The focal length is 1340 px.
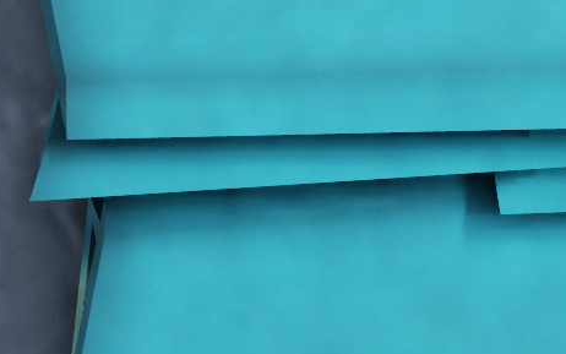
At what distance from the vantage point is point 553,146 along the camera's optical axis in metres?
0.13

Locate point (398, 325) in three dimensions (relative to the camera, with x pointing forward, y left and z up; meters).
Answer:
(0.131, -0.011, -0.014)

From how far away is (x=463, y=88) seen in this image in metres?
0.13

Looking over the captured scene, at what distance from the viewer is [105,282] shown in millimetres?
133

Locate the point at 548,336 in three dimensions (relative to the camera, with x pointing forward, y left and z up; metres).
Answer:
(0.130, -0.025, -0.015)

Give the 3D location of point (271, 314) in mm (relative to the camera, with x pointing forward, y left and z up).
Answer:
(132, 1, -14)

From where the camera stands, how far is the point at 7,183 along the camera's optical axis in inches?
6.41

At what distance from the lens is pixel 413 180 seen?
0.441 feet

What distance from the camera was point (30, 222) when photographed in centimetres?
16.1

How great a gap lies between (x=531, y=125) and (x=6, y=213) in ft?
0.22

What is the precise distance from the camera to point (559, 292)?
0.13 m

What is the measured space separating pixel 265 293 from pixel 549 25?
3.7 cm

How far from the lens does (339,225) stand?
13.3 centimetres

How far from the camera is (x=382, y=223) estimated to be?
133mm
